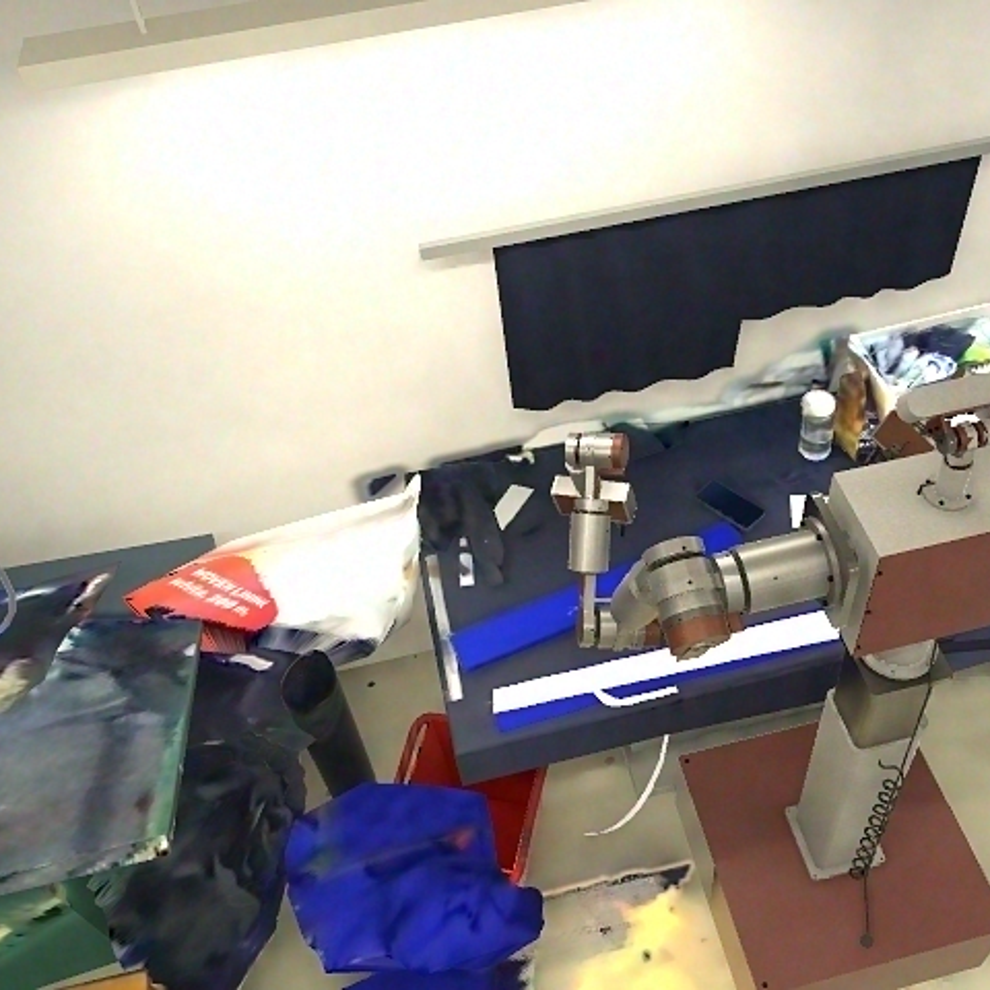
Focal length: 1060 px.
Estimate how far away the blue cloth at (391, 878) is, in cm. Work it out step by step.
Actual size ~ 52.0 cm
Edge pixels: (286, 874), (515, 884)
Apparent size = sqrt((515 - 286)**2 + (884 - 874)**2) = 229 px
Distance = focal length * actual size / apparent size = 1060 * 52.0 / 229 = 240.7 cm
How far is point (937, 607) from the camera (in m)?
1.611
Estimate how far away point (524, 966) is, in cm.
257.1
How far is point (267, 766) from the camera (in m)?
2.486
